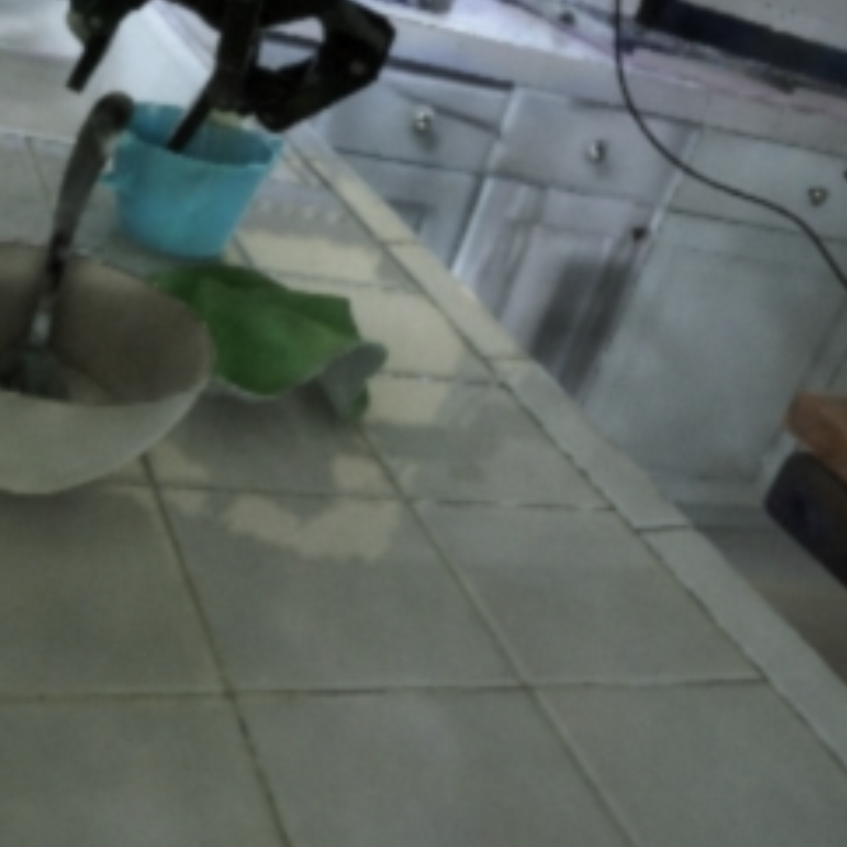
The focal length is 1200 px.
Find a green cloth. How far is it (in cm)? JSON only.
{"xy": [274, 358], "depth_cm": 53.2}
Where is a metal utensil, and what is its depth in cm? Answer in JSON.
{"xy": [26, 362], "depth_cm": 47.3}
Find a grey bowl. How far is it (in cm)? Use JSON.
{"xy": [152, 358], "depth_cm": 48.3}
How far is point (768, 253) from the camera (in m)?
2.166
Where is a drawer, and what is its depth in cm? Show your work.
Location: (533, 131)
Endpoints: (578, 192), (596, 102)
Size in the image = sqrt((596 - 578)**2 + (192 - 102)**2) = 92 px
Actual size ~ 14.9 cm
Distance = focal length * actual size / size in the image = 1200 * 14.9 / 92 = 194.3 cm
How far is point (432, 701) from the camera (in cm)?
39.9
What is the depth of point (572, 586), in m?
0.488
